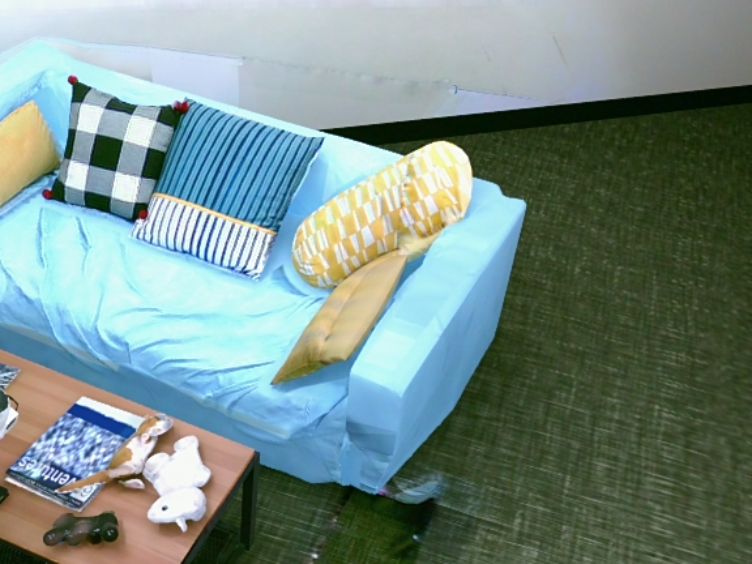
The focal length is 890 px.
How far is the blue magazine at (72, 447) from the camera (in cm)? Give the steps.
Actual size ≈ 26.5 cm
Endpoints: (43, 490), (104, 403)
Size in the image = √((104 − 43)² + (490 − 403)²) = 106 px
Depth = focal length × actual size / size in the image = 890 × 26.5 / 106 = 222.5 cm
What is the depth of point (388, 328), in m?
2.304
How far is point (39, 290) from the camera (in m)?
2.554
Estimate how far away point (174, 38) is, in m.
3.384
